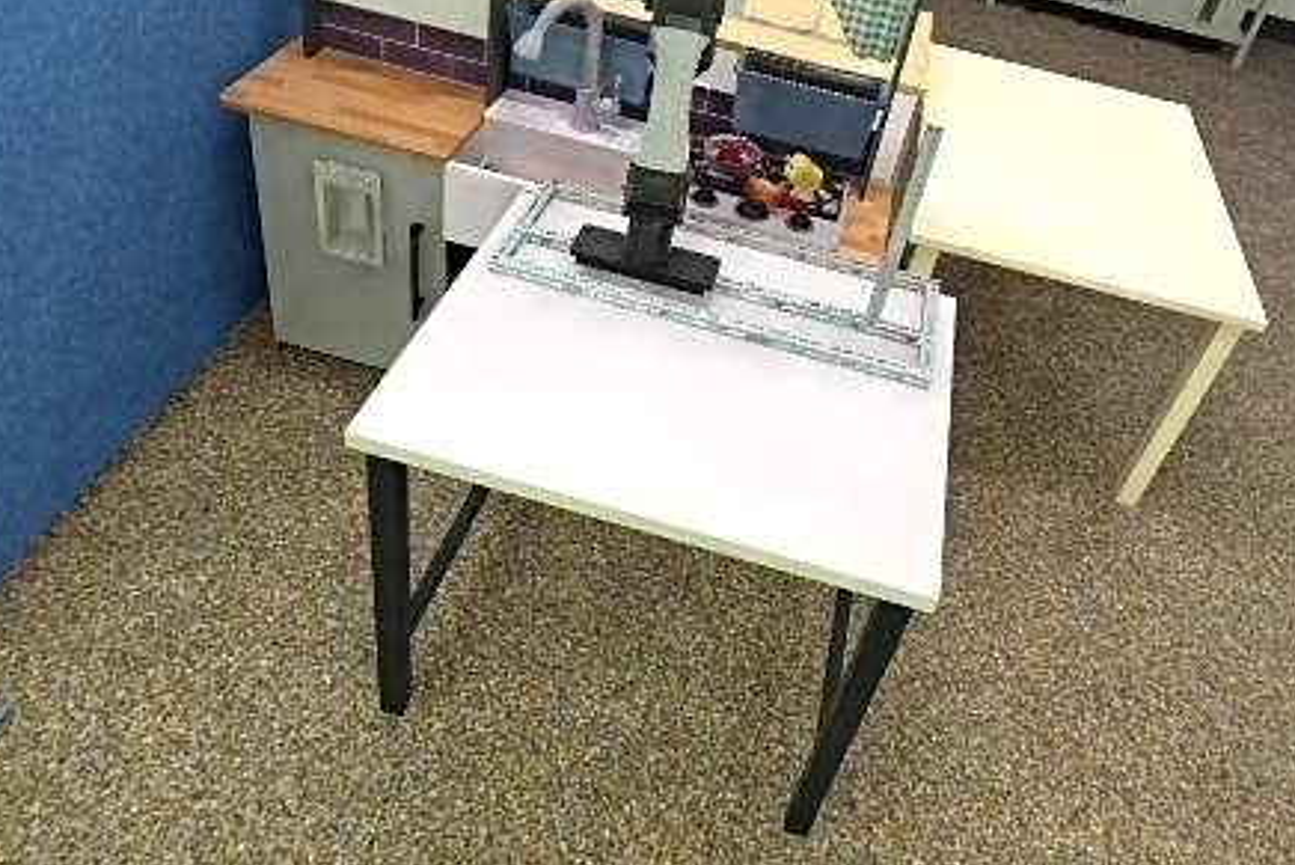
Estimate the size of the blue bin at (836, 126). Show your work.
True size ~ 23.6 cm
Edge pixels: (737, 87), (875, 120)
Size in pixels = sqrt((875 - 737)**2 + (120 - 87)**2) = 142 px
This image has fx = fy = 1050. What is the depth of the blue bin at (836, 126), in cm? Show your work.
Distance from the camera = focal length * true size / size in pixels = 1050 * 23.6 / 142 = 174.5 cm
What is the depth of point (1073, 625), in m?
1.841
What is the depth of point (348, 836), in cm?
136.3
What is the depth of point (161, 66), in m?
1.590
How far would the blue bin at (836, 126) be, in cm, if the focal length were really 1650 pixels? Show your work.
Distance from the camera = focal length * true size / size in pixels = 1650 * 23.6 / 142 = 274.2 cm
